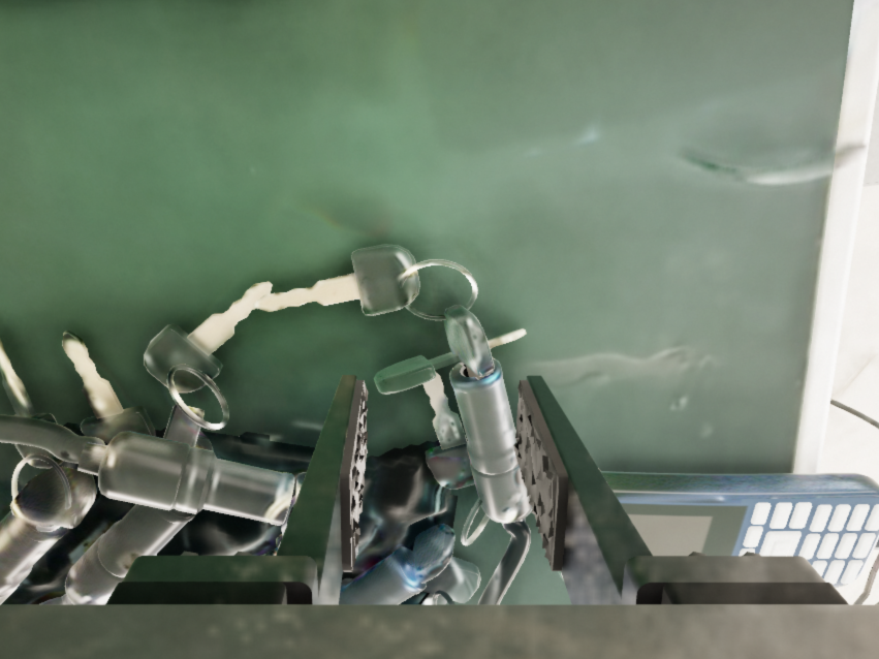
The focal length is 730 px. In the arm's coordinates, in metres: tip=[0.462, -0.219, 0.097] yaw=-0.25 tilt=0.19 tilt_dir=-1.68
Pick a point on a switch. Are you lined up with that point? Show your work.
Switch: at (175, 470)
Where the gripper would land: (429, 321)
Offset right in the picture ~ -0.078 m
Offset up in the picture ~ -0.026 m
Picture right, in the arm's axes = (cos(yaw), sin(yaw)) = (cos(-0.25), sin(-0.25)) = (0.969, -0.247)
Picture up, in the arm's axes = (-sin(yaw), cos(yaw)) = (0.247, 0.969)
Move = offset right * picture right + offset up * picture up = -0.078 * (0.969, -0.247) + (-0.026) * (0.247, 0.969) = (-0.082, -0.006) m
New position = tip + move = (0.462, -0.219) + (-0.082, -0.006) = (0.380, -0.225) m
Distance to move = sqrt((-0.082)**2 + (-0.006)**2) = 0.082 m
Lined up (within 0.02 m)? 0.082 >= 0.02, so no
